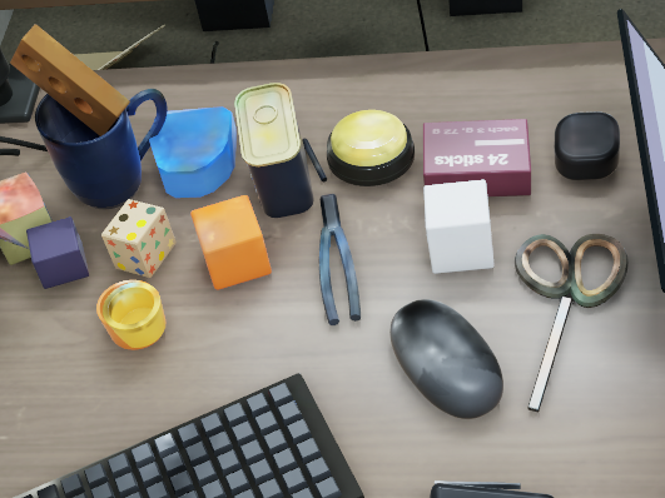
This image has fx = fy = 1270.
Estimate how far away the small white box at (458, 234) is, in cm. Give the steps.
Real span: about 7.8 cm
Endpoints: (453, 182), (462, 271)
Span in pixels = sqrt((462 - 453)^2 + (271 - 182)^2) = 89 px
Distance = focal length * real span / span in pixels = 1270 * 7.8 / 89 = 111.3 cm
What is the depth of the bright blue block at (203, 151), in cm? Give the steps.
Real span: about 7.9 cm
Endpoints: (154, 156), (235, 149)
Span in pixels = sqrt((235 - 154)^2 + (156 - 149)^2) = 81 px
Distance = focal length * real span / span in pixels = 1270 * 7.9 / 81 = 123.9 cm
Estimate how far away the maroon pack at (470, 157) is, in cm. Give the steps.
Real span: about 9.6 cm
Endpoints: (423, 157), (530, 157)
Span in pixels = 530 - 423 = 107 px
Distance = focal length * real span / span in pixels = 1270 * 9.6 / 107 = 113.9 cm
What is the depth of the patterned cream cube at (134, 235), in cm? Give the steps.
Real span: about 6.1 cm
Endpoints: (112, 219), (165, 256)
Span in pixels = sqrt((165 - 112)^2 + (256 - 219)^2) = 65 px
Distance = focal length * real span / span in pixels = 1270 * 6.1 / 65 = 119.2 cm
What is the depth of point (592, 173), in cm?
114.2
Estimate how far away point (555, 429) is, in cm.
100.0
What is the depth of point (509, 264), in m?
1.11
